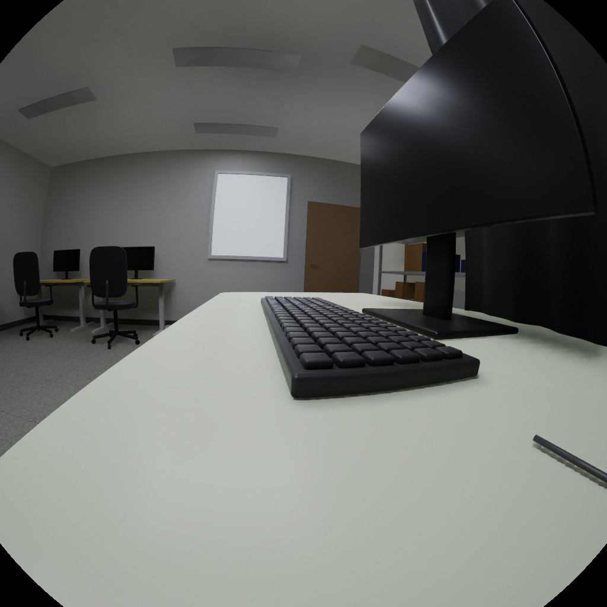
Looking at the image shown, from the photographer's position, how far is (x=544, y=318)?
0.36 m

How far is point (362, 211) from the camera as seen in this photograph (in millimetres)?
610

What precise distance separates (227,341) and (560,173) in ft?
1.16

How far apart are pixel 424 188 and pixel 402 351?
32.2 cm

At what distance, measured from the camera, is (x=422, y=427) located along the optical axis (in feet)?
0.33

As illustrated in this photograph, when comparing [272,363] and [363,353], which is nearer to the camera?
[363,353]

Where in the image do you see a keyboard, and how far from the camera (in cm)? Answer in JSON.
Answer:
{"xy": [318, 350], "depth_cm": 15.8}

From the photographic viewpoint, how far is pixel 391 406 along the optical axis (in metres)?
0.12

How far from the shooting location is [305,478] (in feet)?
0.23

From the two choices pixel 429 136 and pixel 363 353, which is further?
pixel 429 136

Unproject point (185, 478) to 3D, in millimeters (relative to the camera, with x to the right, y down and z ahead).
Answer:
(-37, 54, 65)

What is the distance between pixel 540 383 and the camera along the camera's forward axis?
13.0 centimetres

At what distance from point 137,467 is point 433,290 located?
1.367 feet

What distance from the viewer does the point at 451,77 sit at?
0.25 meters

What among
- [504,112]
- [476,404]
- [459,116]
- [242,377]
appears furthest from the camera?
[459,116]

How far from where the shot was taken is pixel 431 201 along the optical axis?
1.152 feet

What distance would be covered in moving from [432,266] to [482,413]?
32.2 centimetres

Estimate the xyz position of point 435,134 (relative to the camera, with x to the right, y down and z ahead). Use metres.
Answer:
(0.202, -0.260, 0.317)
